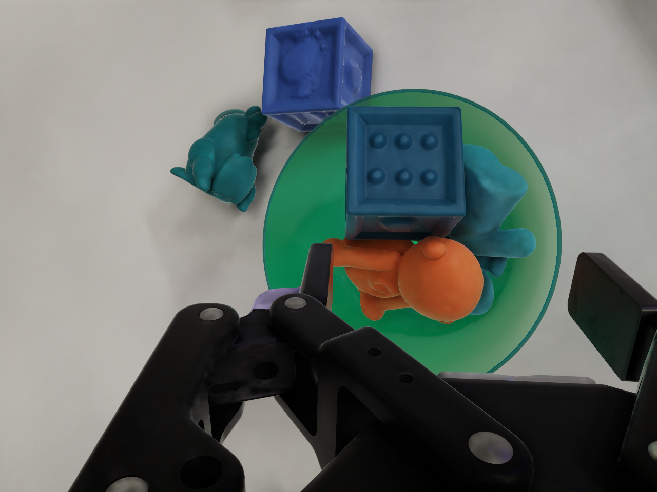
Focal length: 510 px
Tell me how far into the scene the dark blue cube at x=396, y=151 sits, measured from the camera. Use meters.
The depth is 0.24 m.

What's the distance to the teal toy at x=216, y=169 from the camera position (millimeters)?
Looks like 346 mm.

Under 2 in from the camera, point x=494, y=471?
no

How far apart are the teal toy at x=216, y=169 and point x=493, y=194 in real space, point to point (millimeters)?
roughly 188 mm

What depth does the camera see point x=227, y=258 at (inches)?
Point x=227, y=258 sits about 15 in away.

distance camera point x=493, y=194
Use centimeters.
24 cm or so.

